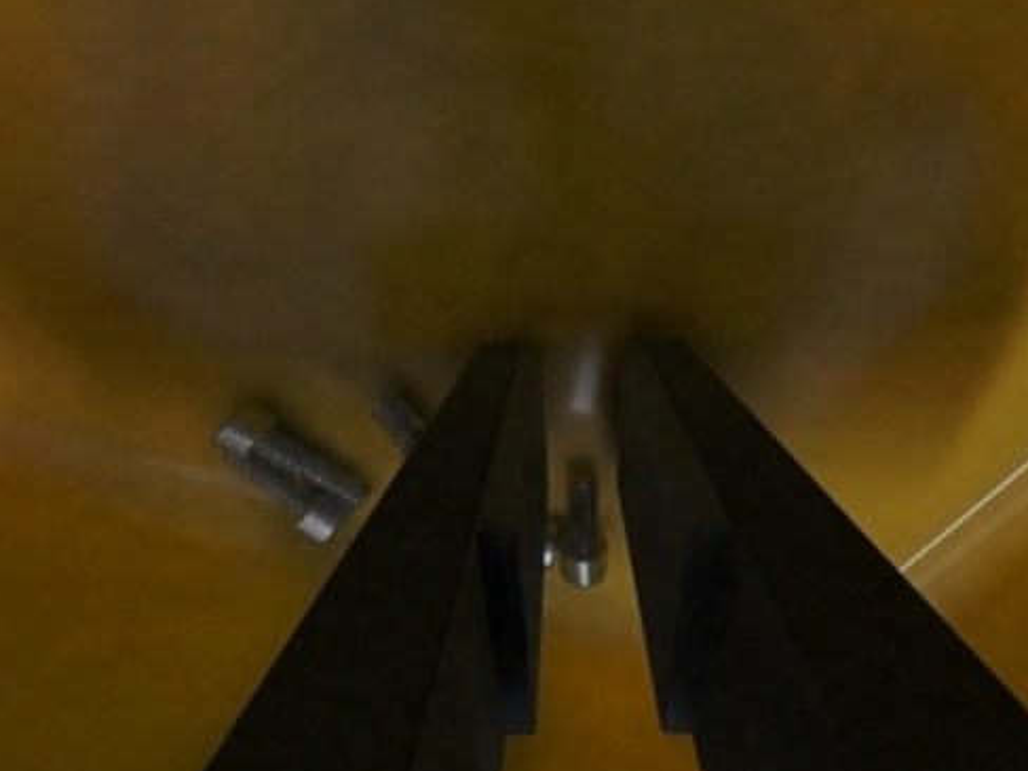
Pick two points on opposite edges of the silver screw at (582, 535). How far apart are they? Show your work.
True size ≈ 2.2 cm
Edge pixels: (582, 467), (582, 586)
Size in pixels = 586 - 467 = 119 px
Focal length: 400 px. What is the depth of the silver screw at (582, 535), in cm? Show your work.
Depth = focal length · true size / size in pixels = 400 · 2.2 / 119 = 7.4 cm
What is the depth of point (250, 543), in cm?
7.6
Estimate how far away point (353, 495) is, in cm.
7.4
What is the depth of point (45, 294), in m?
0.064
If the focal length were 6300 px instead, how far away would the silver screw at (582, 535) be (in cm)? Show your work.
Depth = focal length · true size / size in pixels = 6300 · 2.2 / 119 = 116.5 cm
